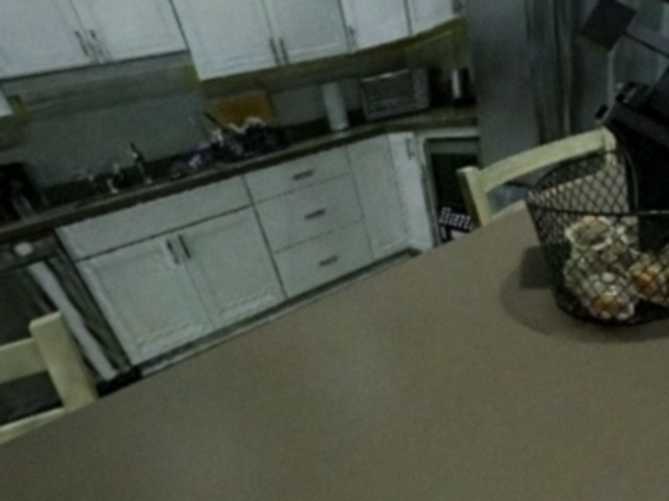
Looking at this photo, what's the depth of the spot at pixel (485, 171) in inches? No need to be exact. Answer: It's roughly 32 inches from the lens.
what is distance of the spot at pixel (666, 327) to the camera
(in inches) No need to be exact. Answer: 11 inches or so.
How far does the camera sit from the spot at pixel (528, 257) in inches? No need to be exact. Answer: It's 18 inches away.
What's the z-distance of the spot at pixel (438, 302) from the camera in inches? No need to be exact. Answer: Around 17 inches.
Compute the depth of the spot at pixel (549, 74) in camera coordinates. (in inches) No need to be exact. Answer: The camera is 50 inches from the spot at pixel (549, 74).
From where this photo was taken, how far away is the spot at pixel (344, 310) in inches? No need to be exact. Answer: I'd estimate 18 inches.
